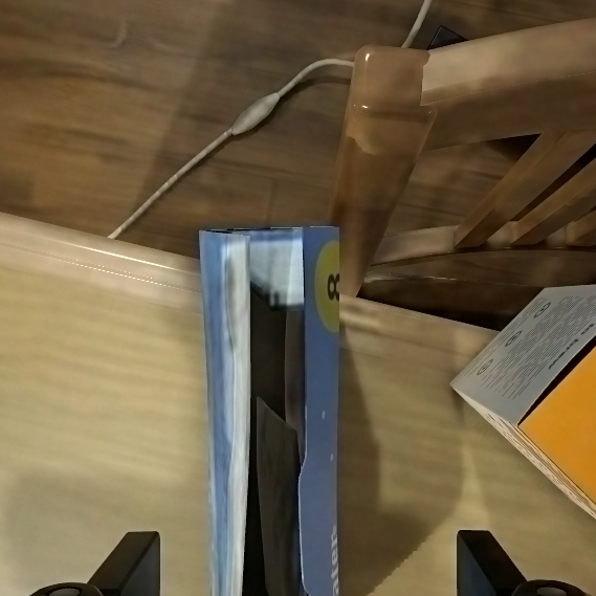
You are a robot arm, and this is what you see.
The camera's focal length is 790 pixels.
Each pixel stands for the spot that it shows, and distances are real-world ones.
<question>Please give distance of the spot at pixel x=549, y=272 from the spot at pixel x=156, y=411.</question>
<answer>87.1 centimeters</answer>
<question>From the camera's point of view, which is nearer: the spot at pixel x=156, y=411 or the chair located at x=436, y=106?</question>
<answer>The chair located at x=436, y=106</answer>
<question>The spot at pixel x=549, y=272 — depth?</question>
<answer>114.8 centimeters</answer>
